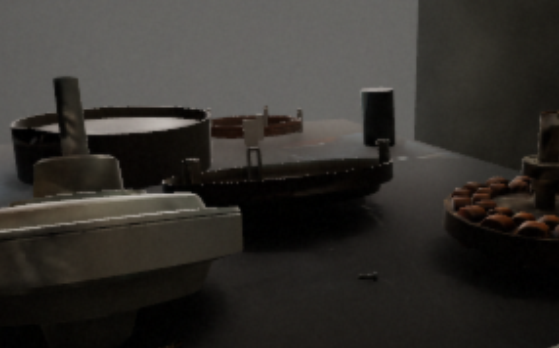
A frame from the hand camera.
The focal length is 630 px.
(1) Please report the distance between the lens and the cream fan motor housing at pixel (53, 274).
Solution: 28.6 centimeters
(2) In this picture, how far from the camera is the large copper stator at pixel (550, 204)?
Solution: 43.8 centimeters
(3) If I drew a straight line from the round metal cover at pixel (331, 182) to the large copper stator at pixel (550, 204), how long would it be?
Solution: 16.2 centimeters
